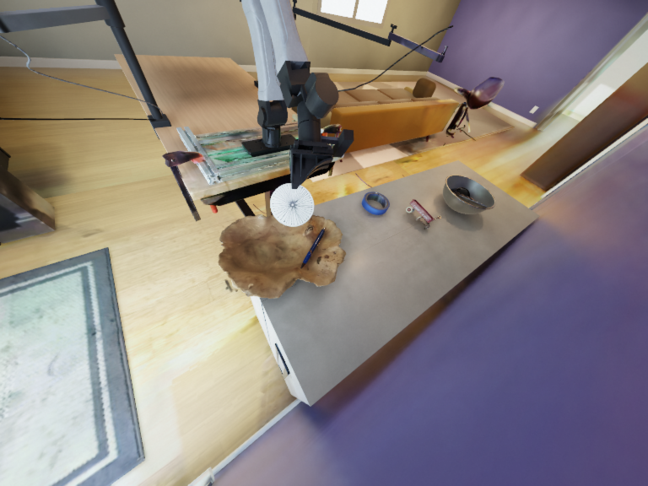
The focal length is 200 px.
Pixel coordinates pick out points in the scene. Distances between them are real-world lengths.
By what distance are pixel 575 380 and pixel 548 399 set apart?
2.0 centimetres

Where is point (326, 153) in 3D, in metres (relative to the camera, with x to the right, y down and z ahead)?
(0.007, -0.212, 0.464)

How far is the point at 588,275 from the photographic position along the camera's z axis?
0.209m

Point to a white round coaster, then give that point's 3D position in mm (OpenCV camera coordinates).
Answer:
(296, 212), at (-66, -74, 470)

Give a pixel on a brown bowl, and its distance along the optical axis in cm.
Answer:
(252, 267), 47.1 cm

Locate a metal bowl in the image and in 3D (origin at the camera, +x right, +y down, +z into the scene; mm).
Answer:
[479, 196], at (633, -190, 799)

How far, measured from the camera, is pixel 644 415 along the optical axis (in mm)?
85

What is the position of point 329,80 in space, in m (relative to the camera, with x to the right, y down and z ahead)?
(0.011, -0.339, 0.411)

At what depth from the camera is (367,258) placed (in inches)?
22.54

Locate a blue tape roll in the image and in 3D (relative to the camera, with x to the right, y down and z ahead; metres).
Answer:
(386,204), at (0.222, -0.138, 0.704)

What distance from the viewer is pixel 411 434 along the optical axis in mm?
178

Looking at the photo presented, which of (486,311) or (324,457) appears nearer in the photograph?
(324,457)

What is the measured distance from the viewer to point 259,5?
461 millimetres

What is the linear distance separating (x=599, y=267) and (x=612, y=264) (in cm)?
1.4

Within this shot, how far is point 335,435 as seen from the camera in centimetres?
29.3

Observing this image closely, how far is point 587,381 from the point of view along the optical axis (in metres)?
0.114

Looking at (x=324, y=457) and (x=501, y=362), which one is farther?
(x=324, y=457)

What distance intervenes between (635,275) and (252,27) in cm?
78.5

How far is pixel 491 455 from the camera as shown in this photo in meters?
0.115

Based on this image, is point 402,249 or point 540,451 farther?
point 402,249
